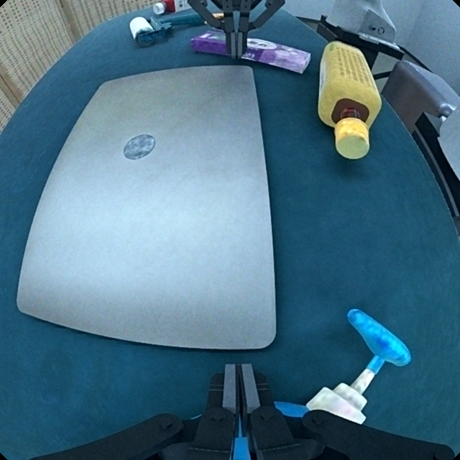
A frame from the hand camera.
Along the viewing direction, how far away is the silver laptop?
about 6.0 inches
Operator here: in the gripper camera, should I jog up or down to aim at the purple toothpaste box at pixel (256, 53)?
up
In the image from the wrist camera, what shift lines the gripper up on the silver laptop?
left by 2.1 inches and up by 4.3 inches
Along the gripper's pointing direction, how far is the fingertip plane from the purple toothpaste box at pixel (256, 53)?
about 5.2 inches
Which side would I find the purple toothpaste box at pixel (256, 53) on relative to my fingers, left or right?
right
